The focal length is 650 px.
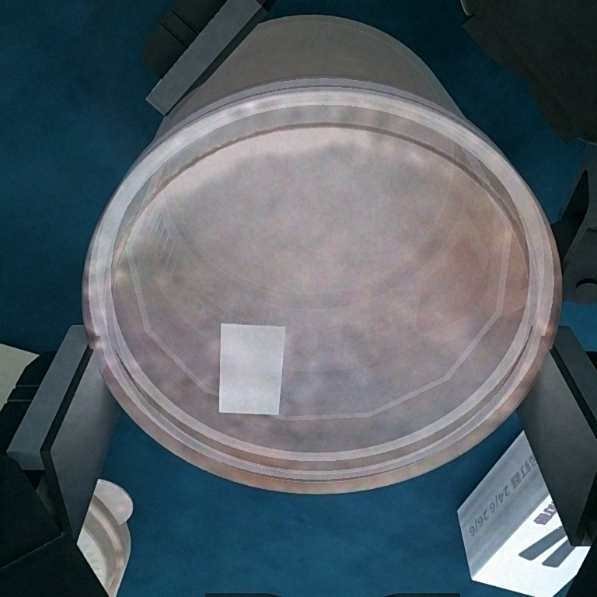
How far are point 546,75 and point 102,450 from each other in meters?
0.107

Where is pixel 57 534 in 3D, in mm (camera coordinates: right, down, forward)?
(-31, 31, 84)

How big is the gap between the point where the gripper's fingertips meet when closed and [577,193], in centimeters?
7.1

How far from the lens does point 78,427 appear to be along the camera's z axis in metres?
0.111

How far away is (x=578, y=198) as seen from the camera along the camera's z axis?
5.98 inches

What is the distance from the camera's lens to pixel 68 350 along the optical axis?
120mm

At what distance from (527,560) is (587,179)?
144 mm

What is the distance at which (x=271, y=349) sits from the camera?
0.397 feet

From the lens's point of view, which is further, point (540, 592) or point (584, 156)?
point (540, 592)

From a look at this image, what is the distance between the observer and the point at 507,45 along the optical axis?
0.371 ft

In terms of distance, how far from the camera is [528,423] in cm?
13.1

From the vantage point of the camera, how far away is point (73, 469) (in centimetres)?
10.9

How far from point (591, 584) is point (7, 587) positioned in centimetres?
6.5

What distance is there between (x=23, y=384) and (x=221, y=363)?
0.036 m

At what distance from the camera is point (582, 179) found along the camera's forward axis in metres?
0.148

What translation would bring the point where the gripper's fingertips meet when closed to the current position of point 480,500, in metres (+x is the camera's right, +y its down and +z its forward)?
(0.064, 0.066, 0.104)

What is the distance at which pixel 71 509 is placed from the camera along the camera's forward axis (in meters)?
0.107

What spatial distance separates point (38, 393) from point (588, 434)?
9.0 centimetres

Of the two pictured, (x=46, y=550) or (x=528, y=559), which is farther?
(x=528, y=559)

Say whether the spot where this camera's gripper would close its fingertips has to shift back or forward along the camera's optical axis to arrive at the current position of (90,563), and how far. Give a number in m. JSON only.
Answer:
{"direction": "forward", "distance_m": 0.026}

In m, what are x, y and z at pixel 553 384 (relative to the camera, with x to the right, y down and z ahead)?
(0.046, 0.016, 0.118)

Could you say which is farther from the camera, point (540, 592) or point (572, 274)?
point (540, 592)

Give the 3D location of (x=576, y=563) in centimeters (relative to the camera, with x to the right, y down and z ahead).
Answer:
(9.8, 9.3, 22.9)

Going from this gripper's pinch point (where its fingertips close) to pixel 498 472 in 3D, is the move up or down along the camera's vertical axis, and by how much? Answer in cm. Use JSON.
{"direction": "down", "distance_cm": 5.4}

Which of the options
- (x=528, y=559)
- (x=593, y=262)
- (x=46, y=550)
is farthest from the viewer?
(x=528, y=559)

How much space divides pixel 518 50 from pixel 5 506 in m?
0.108

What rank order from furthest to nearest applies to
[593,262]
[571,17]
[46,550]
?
1. [593,262]
2. [571,17]
3. [46,550]
